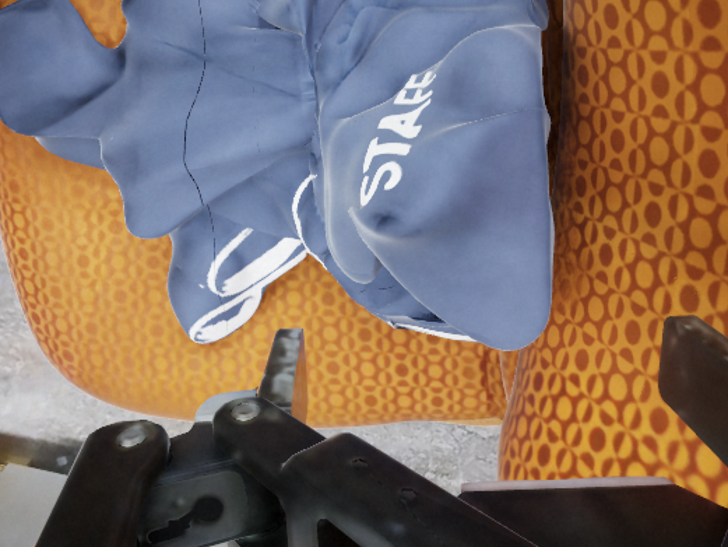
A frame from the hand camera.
> Relative to pixel (412, 481), how far back does the blue hooded sweatshirt at (345, 35) sit? Reply in plain English.
It's 28.2 cm farther away.
> Relative to pixel (509, 141), how far back does pixel (280, 200) sit? Reply in plain English.
It's 18.9 cm farther away.
> Relative to pixel (129, 486), how far back does pixel (355, 206) sit? Reply in plain English.
It's 18.3 cm farther away.
